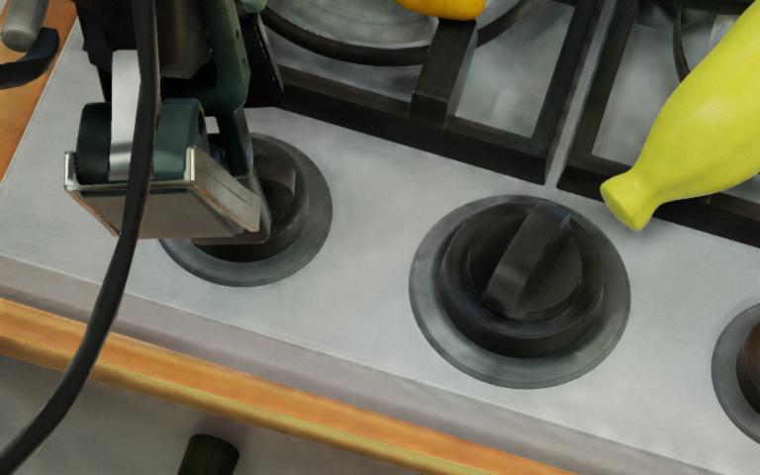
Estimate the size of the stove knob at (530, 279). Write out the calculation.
Actual size ≈ 4.4 cm
Opposite edges: (439, 285), (603, 275)
Apparent size = √((603 - 439)² + (285 - 275)²) = 164 px
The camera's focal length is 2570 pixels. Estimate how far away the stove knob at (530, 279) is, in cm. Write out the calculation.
Depth = focal length × actual size / apparent size = 2570 × 4.4 / 164 = 69.0 cm
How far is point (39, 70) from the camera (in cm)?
49.7
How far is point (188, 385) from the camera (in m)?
0.698
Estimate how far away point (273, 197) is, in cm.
69.6
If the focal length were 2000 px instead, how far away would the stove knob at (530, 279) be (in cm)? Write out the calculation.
Depth = focal length × actual size / apparent size = 2000 × 4.4 / 164 = 53.7 cm
